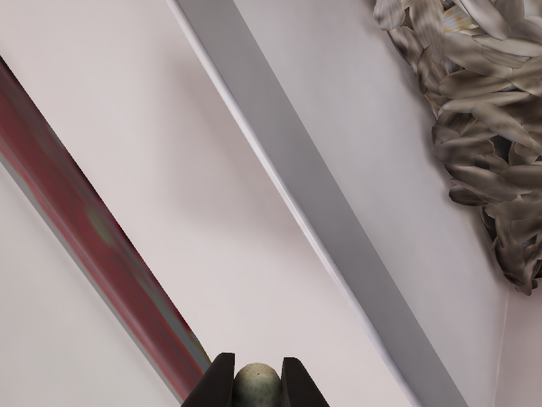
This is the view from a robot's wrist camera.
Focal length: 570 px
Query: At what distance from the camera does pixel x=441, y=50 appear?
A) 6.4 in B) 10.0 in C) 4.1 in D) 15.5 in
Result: A)
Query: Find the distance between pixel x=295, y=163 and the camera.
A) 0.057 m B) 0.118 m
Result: B)
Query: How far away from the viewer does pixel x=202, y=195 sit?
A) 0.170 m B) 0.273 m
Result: B)
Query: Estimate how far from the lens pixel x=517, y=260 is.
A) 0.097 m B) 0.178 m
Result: B)
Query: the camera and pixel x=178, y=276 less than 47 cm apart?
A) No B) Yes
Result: B)
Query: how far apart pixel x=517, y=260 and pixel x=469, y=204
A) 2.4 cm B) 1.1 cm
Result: A)
